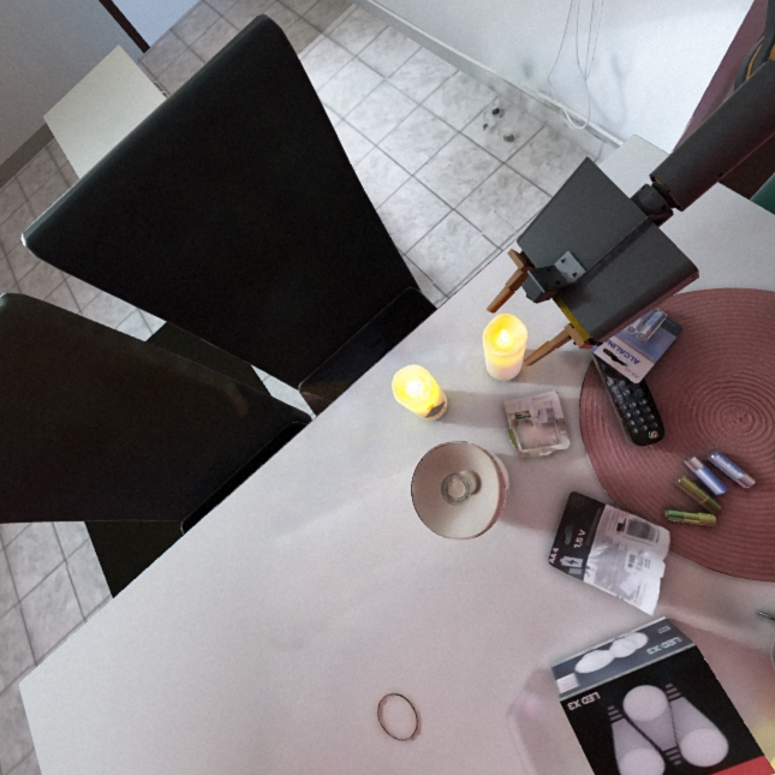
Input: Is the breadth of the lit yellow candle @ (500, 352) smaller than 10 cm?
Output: Yep
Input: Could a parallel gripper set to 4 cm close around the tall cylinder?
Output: Nope
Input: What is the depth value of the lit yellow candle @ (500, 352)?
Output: 36.6 cm
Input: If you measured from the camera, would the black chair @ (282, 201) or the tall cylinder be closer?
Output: The tall cylinder
